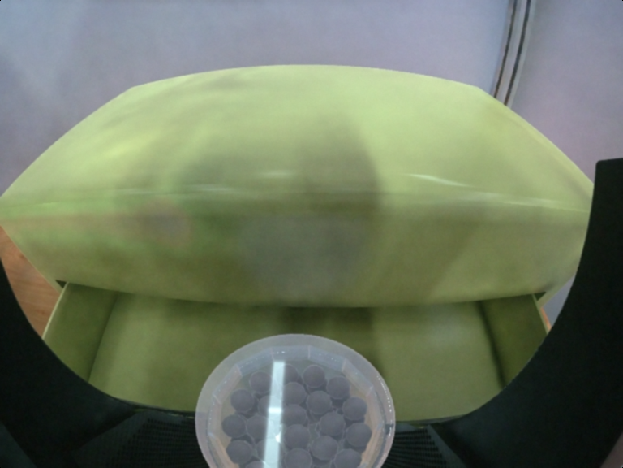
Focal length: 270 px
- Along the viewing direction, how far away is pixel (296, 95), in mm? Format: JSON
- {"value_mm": 102}
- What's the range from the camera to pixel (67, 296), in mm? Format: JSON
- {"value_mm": 98}
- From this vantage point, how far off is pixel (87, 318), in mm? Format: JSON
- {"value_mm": 112}
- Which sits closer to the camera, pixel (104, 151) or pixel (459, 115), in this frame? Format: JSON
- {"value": "pixel (104, 151)"}
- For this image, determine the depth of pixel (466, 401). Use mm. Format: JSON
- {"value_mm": 104}
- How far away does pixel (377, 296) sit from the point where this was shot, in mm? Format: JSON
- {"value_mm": 86}
